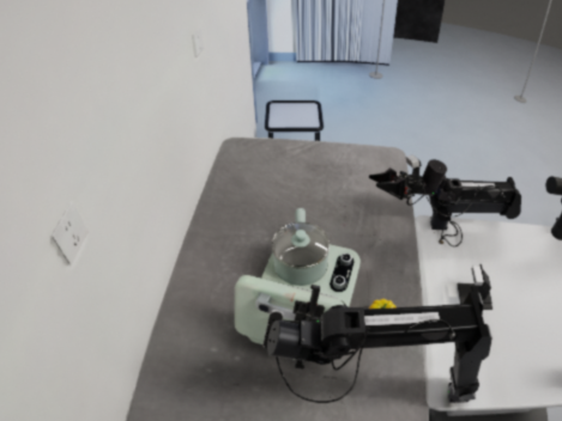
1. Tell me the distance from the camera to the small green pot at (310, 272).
About 104.8cm
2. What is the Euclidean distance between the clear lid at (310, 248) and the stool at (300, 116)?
About 146.4cm
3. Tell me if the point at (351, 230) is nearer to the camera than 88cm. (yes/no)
No
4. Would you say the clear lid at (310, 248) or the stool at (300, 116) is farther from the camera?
The stool
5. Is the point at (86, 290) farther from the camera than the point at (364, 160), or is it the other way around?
The point at (364, 160)
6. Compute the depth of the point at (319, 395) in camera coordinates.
About 91.5cm
